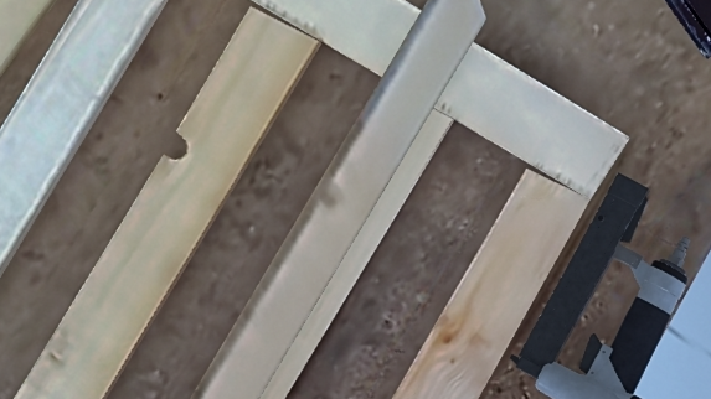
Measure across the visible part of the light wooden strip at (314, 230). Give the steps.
Physical span ≈ 5.8 cm
Edges: (296, 219), (348, 250)
Span in pixels = sqrt((348 - 296)^2 + (250 - 219)^2) = 61 px
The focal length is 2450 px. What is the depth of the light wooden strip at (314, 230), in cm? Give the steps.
Depth = focal length * physical span / span in pixels = 2450 * 5.8 / 61 = 233.0 cm
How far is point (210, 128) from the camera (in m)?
2.37
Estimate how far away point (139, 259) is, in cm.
235.0
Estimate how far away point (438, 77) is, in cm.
235.8
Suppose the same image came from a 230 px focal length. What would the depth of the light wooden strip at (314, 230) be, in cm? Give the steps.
Depth = focal length * physical span / span in pixels = 230 * 5.8 / 61 = 21.9 cm
